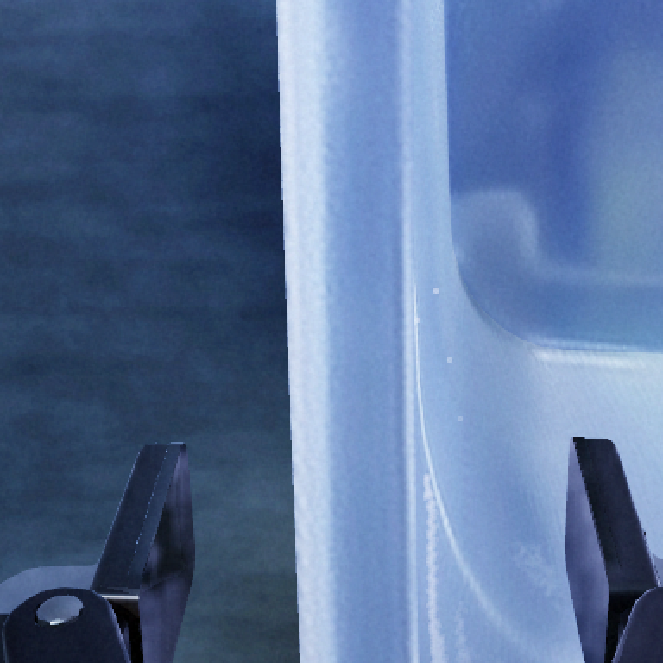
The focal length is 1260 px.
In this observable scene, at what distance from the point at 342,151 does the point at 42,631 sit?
2.62 inches

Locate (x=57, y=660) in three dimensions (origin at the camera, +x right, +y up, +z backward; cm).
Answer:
(-2.8, -3.4, -13.3)

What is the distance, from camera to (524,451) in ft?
0.982

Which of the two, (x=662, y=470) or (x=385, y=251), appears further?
(x=662, y=470)

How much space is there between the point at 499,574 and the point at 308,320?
3.71 inches

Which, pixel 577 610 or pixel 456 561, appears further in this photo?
pixel 456 561

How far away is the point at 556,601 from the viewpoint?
0.804 feet

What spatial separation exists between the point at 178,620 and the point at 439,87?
0.188m

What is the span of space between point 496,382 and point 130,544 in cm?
18.4

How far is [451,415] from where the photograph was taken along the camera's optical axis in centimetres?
27.0

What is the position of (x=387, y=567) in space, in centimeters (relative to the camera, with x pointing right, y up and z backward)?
(0.8, -3.2, -17.5)

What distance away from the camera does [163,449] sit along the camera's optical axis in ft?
0.581

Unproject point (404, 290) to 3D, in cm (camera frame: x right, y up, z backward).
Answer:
(1.0, 0.5, -16.4)

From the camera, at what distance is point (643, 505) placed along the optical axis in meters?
0.291

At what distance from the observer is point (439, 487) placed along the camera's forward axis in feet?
0.776

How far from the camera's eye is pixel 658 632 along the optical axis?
0.436 feet

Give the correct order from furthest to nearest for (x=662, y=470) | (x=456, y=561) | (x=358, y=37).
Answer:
1. (x=662, y=470)
2. (x=456, y=561)
3. (x=358, y=37)

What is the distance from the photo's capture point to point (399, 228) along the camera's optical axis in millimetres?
161

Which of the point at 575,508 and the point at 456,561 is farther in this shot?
the point at 456,561

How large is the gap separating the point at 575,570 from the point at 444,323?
0.129 meters

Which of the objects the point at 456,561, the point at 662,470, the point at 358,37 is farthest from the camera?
the point at 662,470

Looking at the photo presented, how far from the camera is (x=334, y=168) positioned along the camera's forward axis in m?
0.159

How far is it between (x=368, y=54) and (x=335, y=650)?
0.083 meters
